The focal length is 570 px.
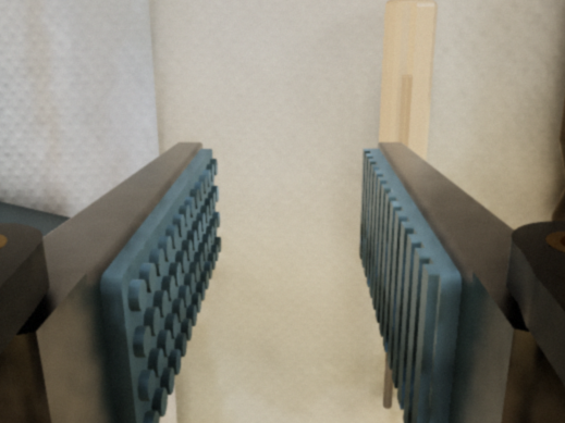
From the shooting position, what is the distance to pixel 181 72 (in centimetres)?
18.8

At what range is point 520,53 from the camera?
0.18 meters

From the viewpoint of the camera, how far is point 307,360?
8.61 inches

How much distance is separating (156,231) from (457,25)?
0.15 meters

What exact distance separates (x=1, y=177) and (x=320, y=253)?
11.2 cm

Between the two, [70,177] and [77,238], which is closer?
[77,238]

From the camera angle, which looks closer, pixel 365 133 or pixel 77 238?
pixel 77 238

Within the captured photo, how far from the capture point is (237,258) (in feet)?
0.68

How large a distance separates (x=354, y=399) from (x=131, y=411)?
0.588 feet

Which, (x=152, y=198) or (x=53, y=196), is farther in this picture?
(x=53, y=196)

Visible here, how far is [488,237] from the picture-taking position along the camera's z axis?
60 mm

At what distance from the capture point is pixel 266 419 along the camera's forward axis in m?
0.23

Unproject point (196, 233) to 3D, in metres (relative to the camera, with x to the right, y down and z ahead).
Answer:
(-0.013, 0.003, 0.087)

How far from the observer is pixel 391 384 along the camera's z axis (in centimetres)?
21.1

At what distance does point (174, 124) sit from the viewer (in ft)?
0.63

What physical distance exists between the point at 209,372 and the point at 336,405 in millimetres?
52

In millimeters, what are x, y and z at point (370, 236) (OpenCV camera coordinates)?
(15, 4, 98)
